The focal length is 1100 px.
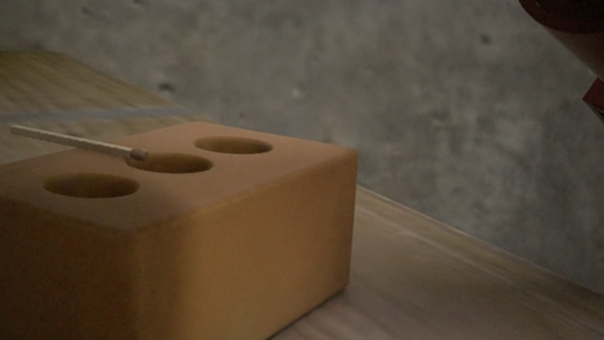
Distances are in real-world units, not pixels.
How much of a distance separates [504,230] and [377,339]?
2.335 feet

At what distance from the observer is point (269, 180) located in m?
0.254

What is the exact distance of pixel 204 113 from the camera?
79.2cm

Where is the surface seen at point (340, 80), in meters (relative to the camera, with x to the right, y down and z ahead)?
(0.029, -0.068, 0.843)

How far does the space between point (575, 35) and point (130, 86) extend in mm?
397

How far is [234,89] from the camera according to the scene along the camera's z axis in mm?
800

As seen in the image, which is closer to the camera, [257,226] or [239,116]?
[257,226]

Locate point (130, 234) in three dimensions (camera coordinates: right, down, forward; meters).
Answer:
(-0.032, 0.012, 0.208)

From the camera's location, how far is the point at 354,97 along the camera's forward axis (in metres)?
0.853

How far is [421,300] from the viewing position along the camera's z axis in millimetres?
297

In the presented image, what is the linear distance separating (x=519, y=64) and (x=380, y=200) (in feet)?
1.839

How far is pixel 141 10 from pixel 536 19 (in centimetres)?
53.4

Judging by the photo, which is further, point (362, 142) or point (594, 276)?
point (594, 276)

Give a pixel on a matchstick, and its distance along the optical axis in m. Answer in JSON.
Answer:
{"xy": [42, 134], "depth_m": 0.275}

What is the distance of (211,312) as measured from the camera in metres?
0.235

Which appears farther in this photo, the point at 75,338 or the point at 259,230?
the point at 259,230

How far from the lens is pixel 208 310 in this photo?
0.766 feet

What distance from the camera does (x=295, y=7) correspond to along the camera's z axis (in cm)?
81.0
